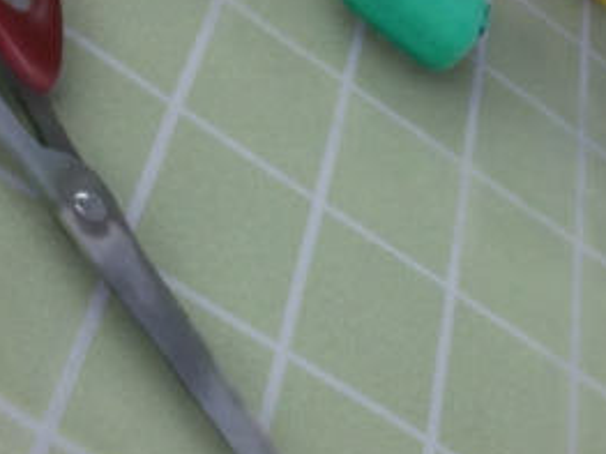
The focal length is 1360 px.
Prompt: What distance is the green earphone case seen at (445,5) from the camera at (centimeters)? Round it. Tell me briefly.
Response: 35 cm from the camera.

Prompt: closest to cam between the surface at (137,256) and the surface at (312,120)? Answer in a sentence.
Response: The surface at (137,256) is closer to the camera.

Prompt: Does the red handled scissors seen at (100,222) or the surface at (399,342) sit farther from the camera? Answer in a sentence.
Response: The surface at (399,342) is the farther one.

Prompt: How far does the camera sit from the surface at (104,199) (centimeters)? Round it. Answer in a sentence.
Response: It's roughly 26 cm from the lens.

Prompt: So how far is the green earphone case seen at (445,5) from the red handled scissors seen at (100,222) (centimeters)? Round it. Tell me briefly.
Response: Roughly 13 cm.

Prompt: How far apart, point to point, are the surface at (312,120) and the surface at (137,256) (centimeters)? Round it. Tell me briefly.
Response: Approximately 8 cm.

